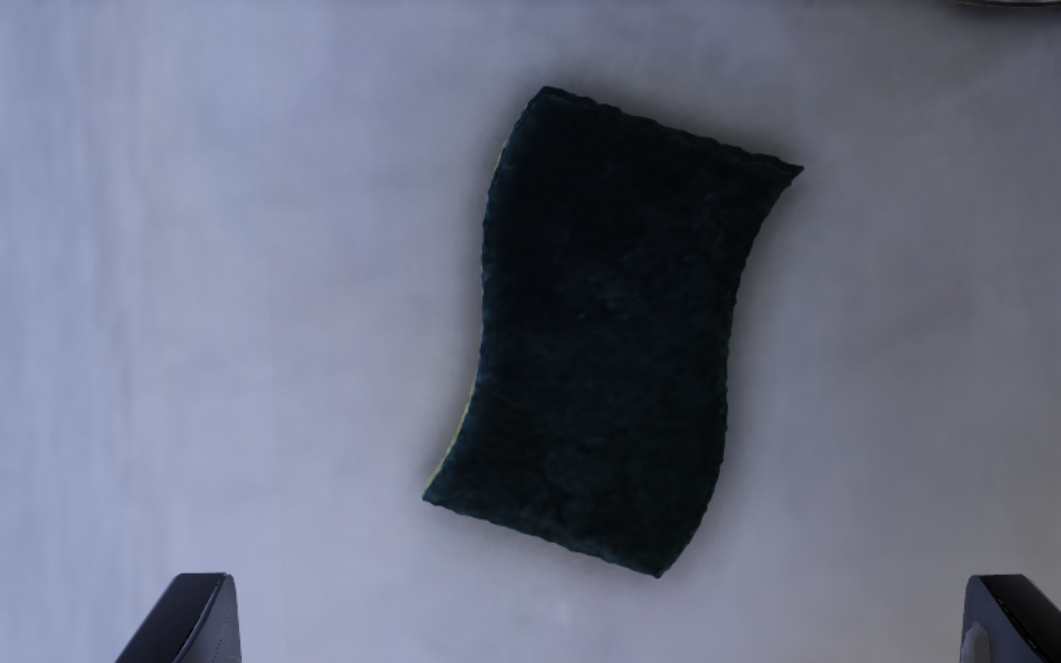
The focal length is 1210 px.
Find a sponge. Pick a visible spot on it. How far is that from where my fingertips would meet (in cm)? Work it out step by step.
Where the fingertips would meet: at (597, 599), depth ≈ 15.7 cm
Sponge: at (679, 218), depth ≈ 30.0 cm
Forward = object depth - fingertip depth = 30.0 - 15.7 = 14.3 cm
Right of the fingertips ≈ 2.8 cm
Down from the fingertips ≈ -6.3 cm
Total distance = √(forward² + right² + down²) = √(14.3² + 2.8² + (-6.3)²) = 15.9 cm
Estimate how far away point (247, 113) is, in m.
0.32
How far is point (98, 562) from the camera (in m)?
0.33
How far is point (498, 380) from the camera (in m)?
0.31
